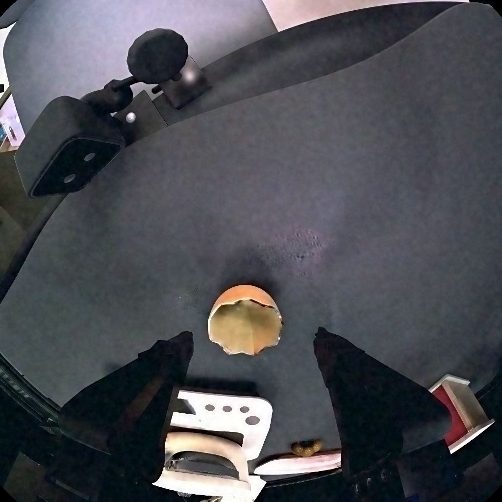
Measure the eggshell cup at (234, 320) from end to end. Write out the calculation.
Physical size ≈ 4.0 cm
Opposite edges: (208, 320), (282, 320)
Size in the image = 282 - 208 = 74 px
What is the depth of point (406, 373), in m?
0.212
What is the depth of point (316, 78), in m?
0.099
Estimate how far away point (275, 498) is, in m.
0.392
